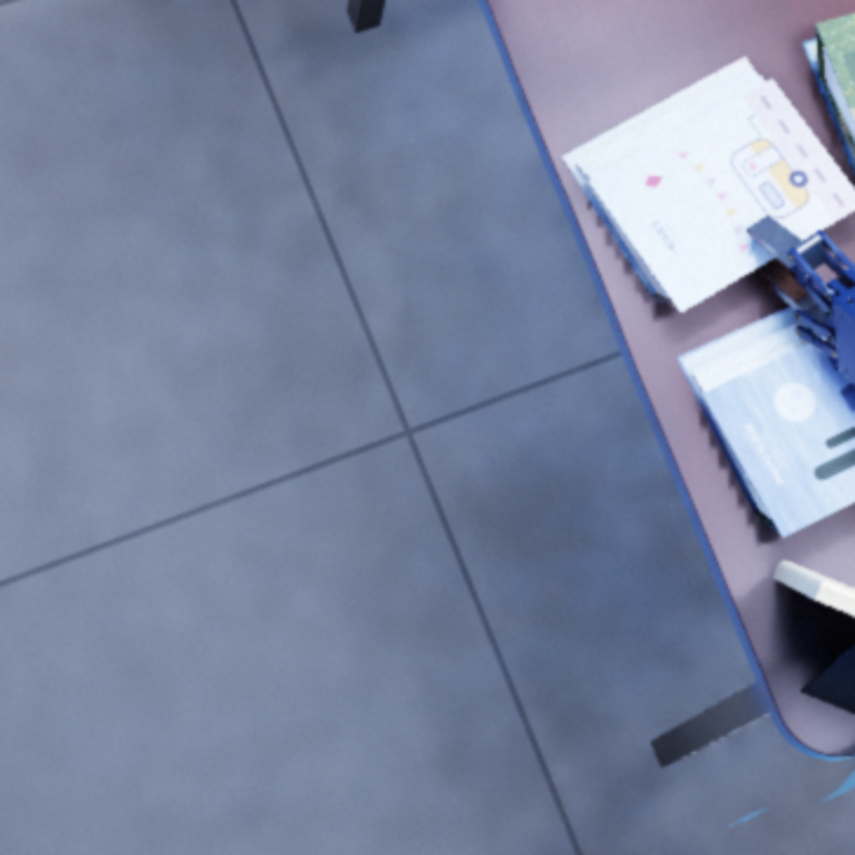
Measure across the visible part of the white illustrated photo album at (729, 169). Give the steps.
True span ≈ 18.1 cm
Edge pixels: (613, 239), (807, 124)
Apparent span = sqrt((807 - 613)^2 + (239 - 124)^2) = 226 px
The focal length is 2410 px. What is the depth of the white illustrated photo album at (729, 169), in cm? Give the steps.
Depth = focal length * true span / apparent span = 2410 * 18.1 / 226 = 193.0 cm
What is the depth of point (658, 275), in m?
1.838
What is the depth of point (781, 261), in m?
1.823
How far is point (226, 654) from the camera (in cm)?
245.3
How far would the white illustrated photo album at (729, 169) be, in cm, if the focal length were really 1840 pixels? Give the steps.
Depth = focal length * true span / apparent span = 1840 * 18.1 / 226 = 147.4 cm
